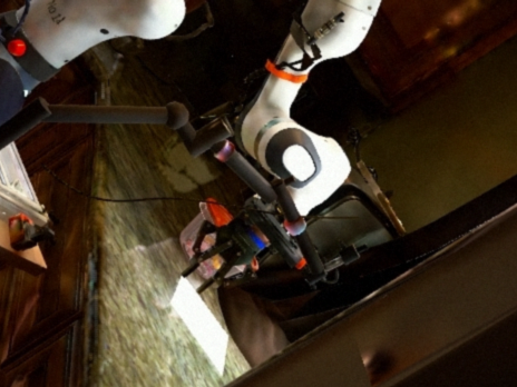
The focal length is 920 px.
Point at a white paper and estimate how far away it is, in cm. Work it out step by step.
Position in the image: (184, 307)
Endpoints: (177, 287), (225, 355)
Apparent span = √((225 - 177)² + (355 - 287)²) = 83 px
Actual span ≈ 15.0 cm
Depth = focal length × actual span / apparent span = 920 × 15.0 / 83 = 166.3 cm
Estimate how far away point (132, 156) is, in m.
1.877
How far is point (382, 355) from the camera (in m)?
0.637
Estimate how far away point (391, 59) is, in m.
2.554
